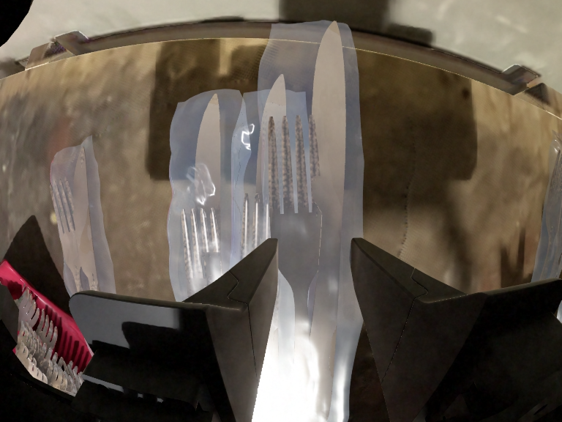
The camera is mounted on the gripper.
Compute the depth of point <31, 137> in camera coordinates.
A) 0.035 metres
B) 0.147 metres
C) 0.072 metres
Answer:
B
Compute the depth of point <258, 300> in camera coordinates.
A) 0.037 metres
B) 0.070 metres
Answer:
B
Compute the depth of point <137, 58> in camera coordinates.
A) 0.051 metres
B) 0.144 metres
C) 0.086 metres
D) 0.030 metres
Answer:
B
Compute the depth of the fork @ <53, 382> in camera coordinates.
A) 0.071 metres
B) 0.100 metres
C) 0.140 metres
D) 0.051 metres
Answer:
C
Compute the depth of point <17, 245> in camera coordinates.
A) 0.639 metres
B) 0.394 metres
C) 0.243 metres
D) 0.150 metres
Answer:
D
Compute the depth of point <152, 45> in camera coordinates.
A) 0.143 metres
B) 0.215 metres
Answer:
A
